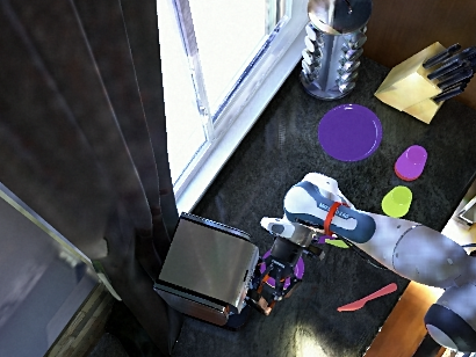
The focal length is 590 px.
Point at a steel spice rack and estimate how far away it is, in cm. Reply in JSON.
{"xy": [330, 0], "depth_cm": 152.9}
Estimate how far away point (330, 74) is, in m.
1.714
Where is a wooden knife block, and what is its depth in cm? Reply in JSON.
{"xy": [409, 90], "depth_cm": 165.7}
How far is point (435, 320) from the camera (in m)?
1.086
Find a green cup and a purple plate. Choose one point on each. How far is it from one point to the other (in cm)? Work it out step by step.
Green cup: at (398, 206), depth ≈ 162.9 cm
Purple plate: at (351, 123), depth ≈ 178.5 cm
Gap across the image ≈ 27.7 cm
Depth gap = 178.5 − 162.9 = 15.6 cm
Distance = √(gap across the image² + depth gap²) = √(27.7² + 15.6²) = 31.8 cm
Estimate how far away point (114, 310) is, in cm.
165.8
